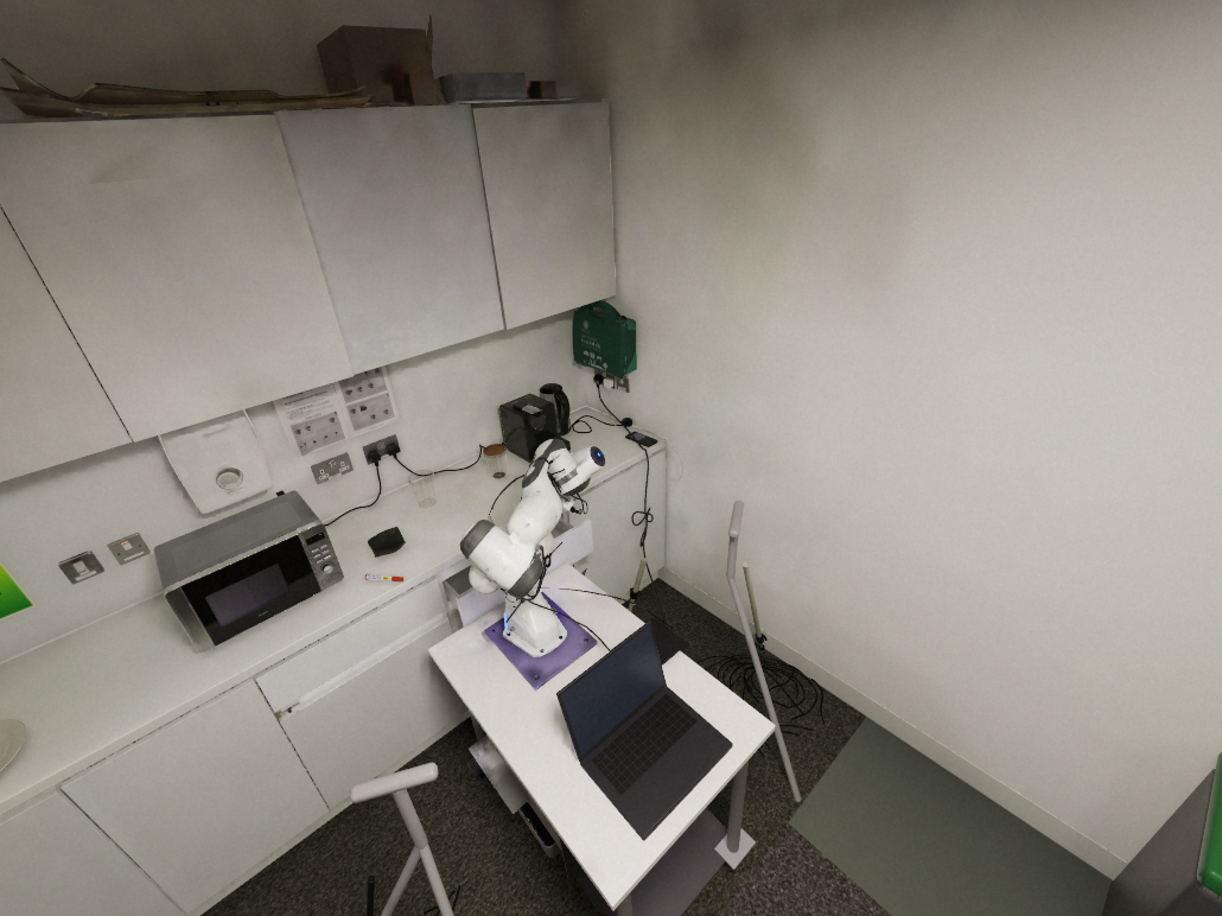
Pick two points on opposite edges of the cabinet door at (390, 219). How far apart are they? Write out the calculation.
Actual span ≈ 59.3 cm
Opposite edges: (313, 243), (484, 191)
Span in pixels = sqrt((484 - 313)^2 + (243 - 191)^2) = 179 px
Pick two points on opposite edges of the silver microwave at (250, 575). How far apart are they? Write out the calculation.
Actual span ≈ 36.8 cm
Opposite edges: (224, 518), (269, 617)
Span in pixels = sqrt((269 - 224)^2 + (617 - 518)^2) = 109 px
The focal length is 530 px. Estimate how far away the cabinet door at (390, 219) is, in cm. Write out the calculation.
Distance = focal length * actual span / span in pixels = 530 * 59.3 / 179 = 175.6 cm
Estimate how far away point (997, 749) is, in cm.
176.8
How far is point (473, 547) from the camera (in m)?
1.237
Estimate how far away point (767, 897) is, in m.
1.668
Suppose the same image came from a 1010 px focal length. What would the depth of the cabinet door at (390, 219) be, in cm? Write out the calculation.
Distance = focal length * actual span / span in pixels = 1010 * 59.3 / 179 = 334.6 cm
